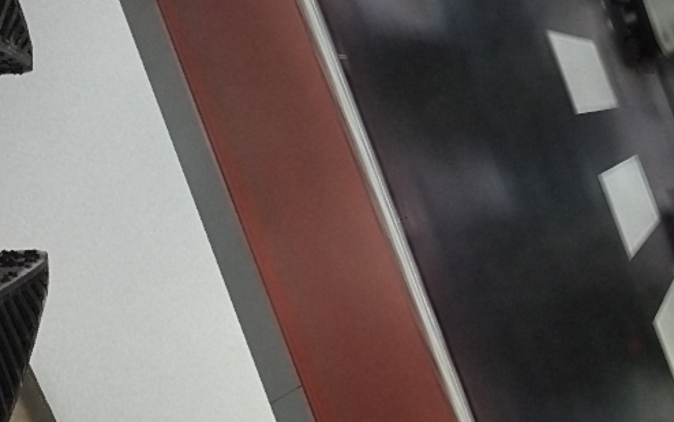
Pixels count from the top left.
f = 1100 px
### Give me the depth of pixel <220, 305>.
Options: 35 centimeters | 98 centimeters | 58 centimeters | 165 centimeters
58 centimeters

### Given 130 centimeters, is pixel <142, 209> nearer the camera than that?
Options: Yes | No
Yes

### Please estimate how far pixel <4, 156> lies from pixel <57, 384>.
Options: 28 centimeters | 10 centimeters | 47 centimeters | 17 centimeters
10 centimeters

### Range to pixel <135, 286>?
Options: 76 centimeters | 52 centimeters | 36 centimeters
52 centimeters

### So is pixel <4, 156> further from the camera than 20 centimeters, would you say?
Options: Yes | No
Yes

